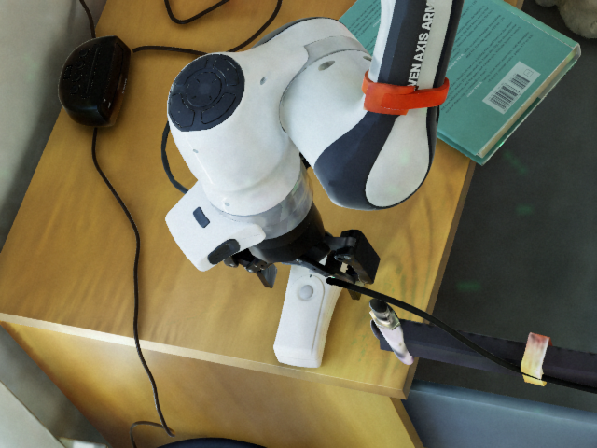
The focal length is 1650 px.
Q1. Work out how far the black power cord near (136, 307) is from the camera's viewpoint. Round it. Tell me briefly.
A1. Approximately 1.7 m.

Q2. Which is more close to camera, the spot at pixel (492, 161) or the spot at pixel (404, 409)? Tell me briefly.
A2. That's the spot at pixel (404, 409).

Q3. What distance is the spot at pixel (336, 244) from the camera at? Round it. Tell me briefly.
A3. About 1.5 m from the camera.

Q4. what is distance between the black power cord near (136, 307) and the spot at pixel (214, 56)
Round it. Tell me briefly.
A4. Estimated: 0.4 m.

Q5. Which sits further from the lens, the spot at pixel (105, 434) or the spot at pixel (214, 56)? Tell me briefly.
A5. The spot at pixel (105, 434) is deeper.

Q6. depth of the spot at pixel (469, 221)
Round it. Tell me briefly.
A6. Looks like 1.9 m.

